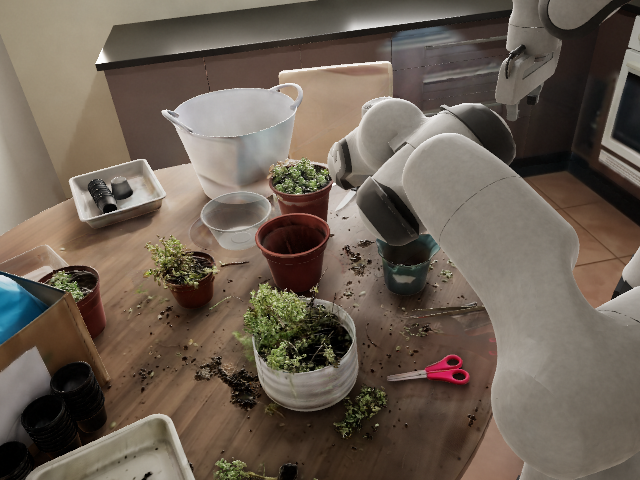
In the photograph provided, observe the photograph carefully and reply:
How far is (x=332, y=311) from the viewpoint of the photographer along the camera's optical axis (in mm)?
874

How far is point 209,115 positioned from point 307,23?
109.7 centimetres

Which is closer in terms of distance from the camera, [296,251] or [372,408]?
[372,408]

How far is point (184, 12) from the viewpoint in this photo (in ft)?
8.57

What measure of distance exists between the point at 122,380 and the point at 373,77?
1.23 metres

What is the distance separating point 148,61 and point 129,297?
1.32 m

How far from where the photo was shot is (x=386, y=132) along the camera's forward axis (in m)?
0.72

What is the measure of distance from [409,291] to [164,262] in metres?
0.49

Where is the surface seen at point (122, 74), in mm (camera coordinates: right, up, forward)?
(-798, 669, 2115)

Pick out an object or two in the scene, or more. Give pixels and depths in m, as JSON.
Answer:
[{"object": "white planter", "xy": [299, 344], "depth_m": 0.863}, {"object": "empty terracotta pot", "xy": [304, 253], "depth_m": 0.993}, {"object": "clear plastic bowl", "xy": [239, 218], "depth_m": 1.282}]

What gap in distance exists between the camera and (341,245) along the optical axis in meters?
1.20

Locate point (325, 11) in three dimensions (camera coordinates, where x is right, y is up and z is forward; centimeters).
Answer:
(2.5, 108.1, 249.4)

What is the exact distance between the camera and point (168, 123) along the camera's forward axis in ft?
7.44

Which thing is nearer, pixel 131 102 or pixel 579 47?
pixel 131 102

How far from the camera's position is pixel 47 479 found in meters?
0.74

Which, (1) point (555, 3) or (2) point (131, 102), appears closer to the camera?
(1) point (555, 3)

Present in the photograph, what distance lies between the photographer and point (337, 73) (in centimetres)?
170.5

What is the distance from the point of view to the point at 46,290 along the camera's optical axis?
2.722 feet
